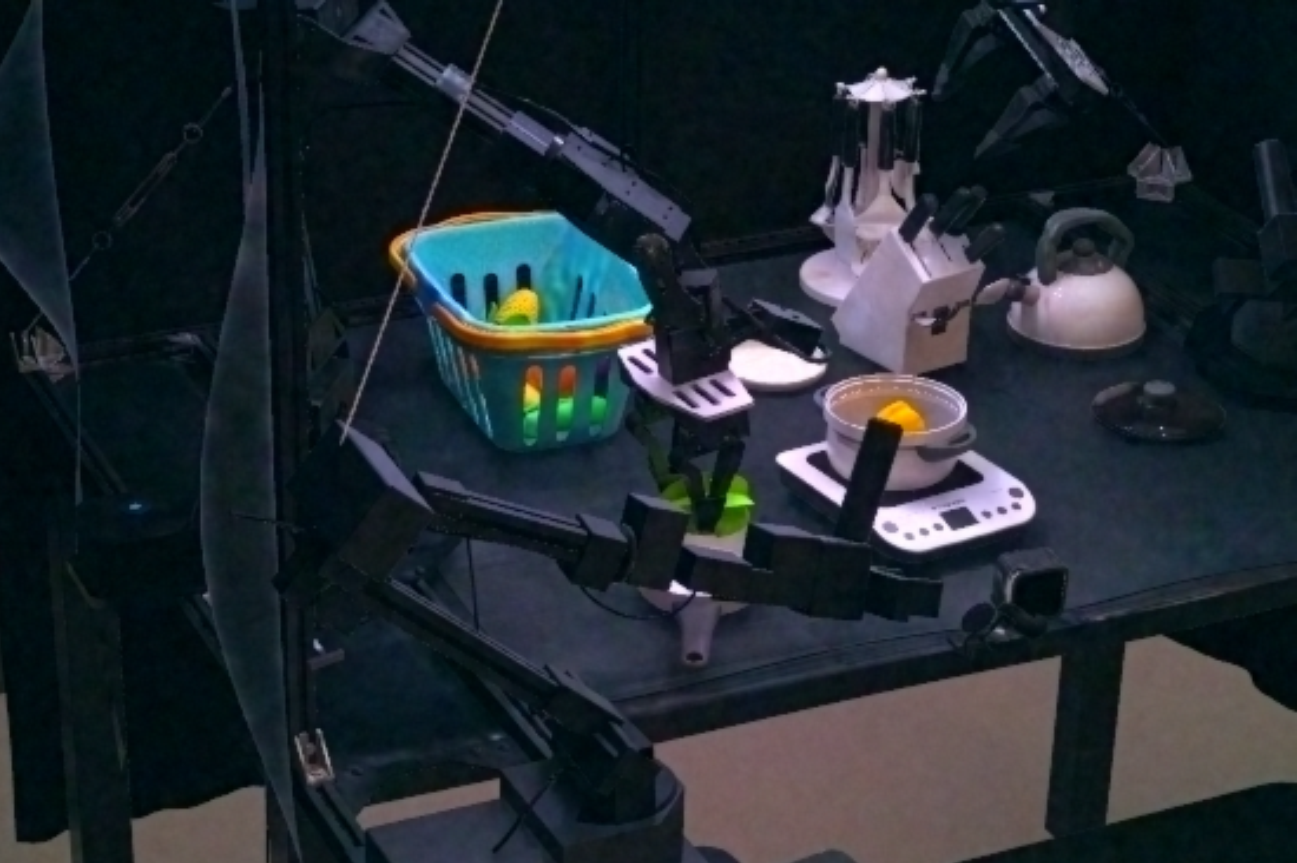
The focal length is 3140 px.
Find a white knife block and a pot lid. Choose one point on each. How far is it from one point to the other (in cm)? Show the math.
White knife block: pixel (913, 347), depth ≈ 277.5 cm
Pot lid: pixel (1133, 411), depth ≈ 270.3 cm
Gap across the image ≈ 19.0 cm
Depth gap = 277.5 − 270.3 = 7.2 cm
Total distance = √(gap across the image² + depth gap²) = √(19.0² + 7.2²) = 20.3 cm
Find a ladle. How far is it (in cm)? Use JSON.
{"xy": [821, 220], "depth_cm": 295.1}
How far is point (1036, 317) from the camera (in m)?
2.835
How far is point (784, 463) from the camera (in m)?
2.564
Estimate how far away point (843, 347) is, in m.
2.856
